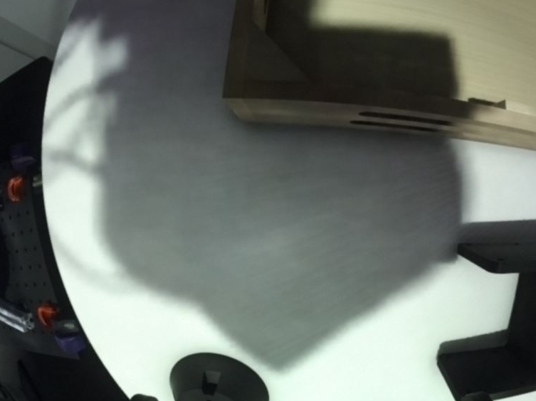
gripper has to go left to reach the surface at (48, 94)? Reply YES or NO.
YES
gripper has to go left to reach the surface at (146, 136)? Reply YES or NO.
YES
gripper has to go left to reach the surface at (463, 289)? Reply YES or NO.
NO
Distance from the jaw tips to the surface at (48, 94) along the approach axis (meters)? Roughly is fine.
~0.11 m
